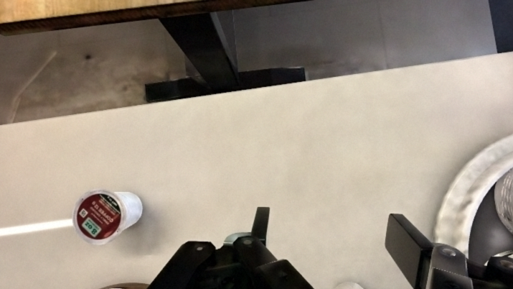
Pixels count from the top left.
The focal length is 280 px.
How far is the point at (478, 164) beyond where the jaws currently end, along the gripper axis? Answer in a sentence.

I'd say 11.8 centimetres.

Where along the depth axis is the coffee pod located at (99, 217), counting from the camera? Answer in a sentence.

It's roughly 24.9 centimetres from the lens.

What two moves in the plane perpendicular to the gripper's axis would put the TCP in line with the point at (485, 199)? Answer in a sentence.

The in-plane displacement from the gripper axis to the point at (485, 199) amounts to 17.7 centimetres right and 2.9 centimetres down.

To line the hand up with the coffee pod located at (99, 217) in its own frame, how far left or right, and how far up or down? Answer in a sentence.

Move the gripper 18.9 centimetres left and 3.4 centimetres down.

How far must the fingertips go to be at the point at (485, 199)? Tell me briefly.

Close to 21.3 centimetres.

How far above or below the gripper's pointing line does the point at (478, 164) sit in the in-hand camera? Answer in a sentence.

Moving 0.6 centimetres up aligns it.

